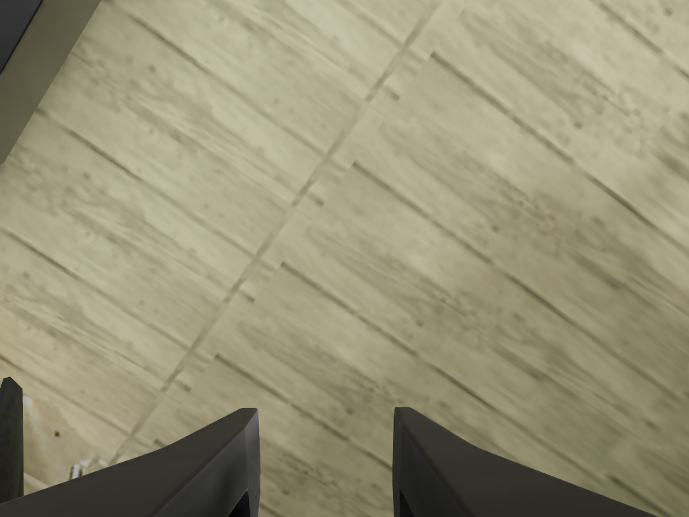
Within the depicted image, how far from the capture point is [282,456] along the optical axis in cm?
122.9

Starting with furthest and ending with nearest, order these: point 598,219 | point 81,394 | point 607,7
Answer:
1. point 81,394
2. point 598,219
3. point 607,7

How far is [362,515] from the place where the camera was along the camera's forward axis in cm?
126.4

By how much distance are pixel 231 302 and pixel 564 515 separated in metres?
1.09

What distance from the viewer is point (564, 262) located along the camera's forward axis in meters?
1.12

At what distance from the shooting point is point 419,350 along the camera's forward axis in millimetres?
1169

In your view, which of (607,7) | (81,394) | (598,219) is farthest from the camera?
(81,394)

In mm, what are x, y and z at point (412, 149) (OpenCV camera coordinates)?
(89, -144, 1073)

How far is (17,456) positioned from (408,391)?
544mm

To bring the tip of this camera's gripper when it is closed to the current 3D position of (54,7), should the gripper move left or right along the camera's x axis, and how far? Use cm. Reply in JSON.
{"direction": "left", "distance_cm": 29.0}

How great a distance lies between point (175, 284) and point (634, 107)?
2.158 ft

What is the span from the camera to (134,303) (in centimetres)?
114.8

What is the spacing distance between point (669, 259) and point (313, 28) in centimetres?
57.5

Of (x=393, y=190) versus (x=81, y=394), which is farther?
(x=81, y=394)

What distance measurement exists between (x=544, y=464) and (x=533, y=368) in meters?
0.16

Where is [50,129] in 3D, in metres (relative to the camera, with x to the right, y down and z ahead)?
(-0.384, -0.169, 1.067)

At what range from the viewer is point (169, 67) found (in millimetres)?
1040

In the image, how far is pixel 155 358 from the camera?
1176 millimetres

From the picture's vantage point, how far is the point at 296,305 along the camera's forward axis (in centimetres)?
114.7

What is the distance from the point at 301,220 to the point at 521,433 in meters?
0.46

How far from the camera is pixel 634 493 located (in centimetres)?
124.7

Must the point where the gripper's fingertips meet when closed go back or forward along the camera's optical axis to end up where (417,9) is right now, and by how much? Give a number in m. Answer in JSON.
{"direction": "forward", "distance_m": 0.883}

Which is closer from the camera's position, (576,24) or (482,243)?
(576,24)

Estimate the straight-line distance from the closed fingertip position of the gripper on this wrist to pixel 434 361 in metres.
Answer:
1.06

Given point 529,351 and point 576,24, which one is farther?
point 529,351

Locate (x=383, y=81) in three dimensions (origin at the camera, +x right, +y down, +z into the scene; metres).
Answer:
(0.050, -0.227, 1.044)

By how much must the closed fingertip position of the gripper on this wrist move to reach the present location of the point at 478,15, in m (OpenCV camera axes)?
(0.170, -0.333, 0.885)
